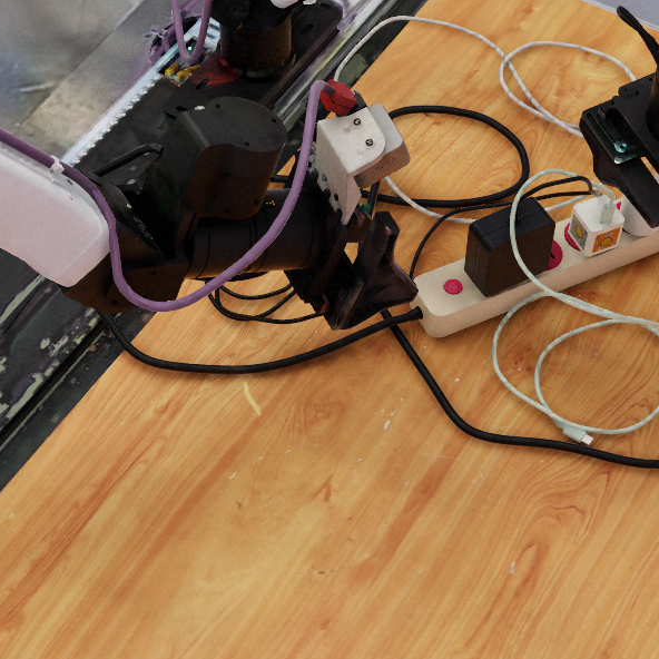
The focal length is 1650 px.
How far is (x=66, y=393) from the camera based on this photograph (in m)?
1.295

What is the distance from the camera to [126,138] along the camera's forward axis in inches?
56.60

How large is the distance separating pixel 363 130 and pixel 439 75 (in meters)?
0.420

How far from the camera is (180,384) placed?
1.286m

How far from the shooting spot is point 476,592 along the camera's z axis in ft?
3.868

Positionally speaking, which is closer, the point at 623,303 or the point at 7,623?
the point at 7,623

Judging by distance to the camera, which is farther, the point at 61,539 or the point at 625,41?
the point at 625,41

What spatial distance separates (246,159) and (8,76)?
0.512 meters

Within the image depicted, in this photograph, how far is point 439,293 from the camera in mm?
1308

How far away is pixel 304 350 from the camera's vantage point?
51.50 inches

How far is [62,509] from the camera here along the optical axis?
1.216 metres

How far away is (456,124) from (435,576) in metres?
0.455

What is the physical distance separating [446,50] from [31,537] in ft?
2.007

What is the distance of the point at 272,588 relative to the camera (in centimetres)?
117.9

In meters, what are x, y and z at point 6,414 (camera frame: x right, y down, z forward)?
(-0.248, 0.065, 1.263)

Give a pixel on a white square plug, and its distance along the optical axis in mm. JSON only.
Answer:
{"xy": [586, 223], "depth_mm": 1308}

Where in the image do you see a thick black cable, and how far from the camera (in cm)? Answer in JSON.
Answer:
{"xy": [414, 356], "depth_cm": 129.7}

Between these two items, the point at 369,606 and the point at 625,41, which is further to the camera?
the point at 625,41

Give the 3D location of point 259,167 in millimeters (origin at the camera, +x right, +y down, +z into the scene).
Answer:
(-44, -104, 1054)
